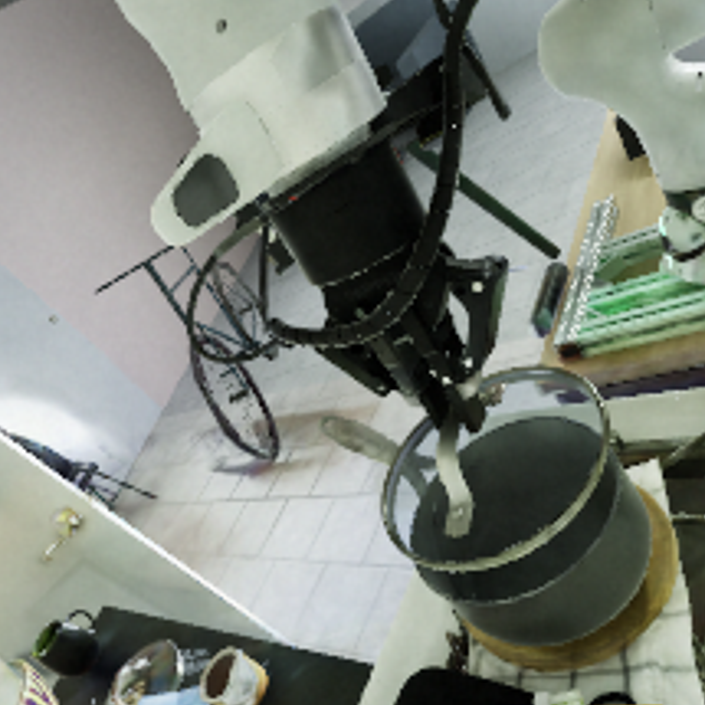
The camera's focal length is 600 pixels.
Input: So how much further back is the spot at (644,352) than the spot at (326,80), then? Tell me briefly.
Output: 60.6 centimetres farther.
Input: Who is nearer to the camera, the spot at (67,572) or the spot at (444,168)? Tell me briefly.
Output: The spot at (444,168), it seems.
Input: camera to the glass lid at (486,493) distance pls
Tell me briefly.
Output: 35.9 centimetres or so.
